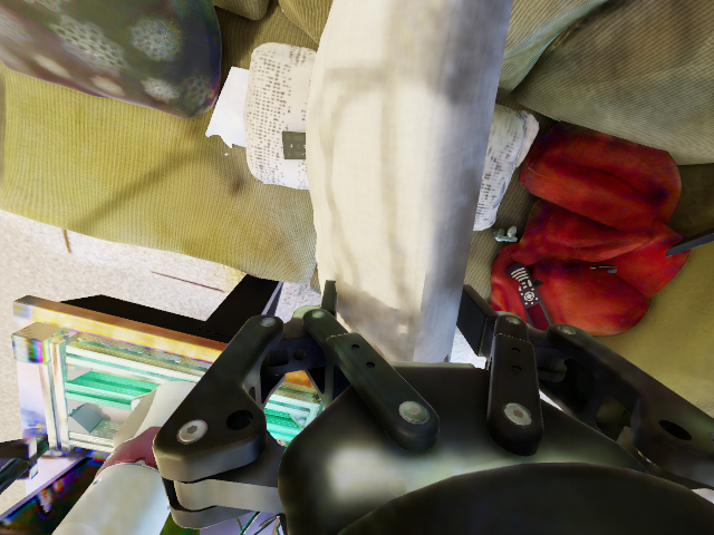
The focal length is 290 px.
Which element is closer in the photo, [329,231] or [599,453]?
[599,453]

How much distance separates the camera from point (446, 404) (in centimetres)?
8.0

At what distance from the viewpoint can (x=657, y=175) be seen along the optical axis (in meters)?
0.638

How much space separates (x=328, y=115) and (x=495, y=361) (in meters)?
0.100

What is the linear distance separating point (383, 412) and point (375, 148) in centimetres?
7.4

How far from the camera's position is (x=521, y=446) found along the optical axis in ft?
0.214

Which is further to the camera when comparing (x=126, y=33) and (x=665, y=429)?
(x=126, y=33)

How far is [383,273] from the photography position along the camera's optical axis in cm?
10.8

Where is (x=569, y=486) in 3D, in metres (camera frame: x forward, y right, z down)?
(0.034, 0.024, 0.025)

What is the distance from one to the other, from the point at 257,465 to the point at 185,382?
0.558 m

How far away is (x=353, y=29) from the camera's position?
82mm

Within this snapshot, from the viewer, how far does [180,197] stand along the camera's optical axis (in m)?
0.742

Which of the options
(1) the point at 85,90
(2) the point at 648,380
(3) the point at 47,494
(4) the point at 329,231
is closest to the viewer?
(2) the point at 648,380

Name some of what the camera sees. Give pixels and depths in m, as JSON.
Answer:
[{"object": "long black bar", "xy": [707, 235], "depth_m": 0.605}, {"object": "red cloth", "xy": [598, 201], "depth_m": 0.659}, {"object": "remote control", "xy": [534, 300], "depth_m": 0.813}]

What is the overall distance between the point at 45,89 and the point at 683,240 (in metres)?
1.439

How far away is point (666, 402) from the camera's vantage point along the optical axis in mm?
81

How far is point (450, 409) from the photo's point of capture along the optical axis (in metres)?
0.078

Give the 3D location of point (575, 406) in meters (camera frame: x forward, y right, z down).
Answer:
(0.110, 0.082, 0.052)
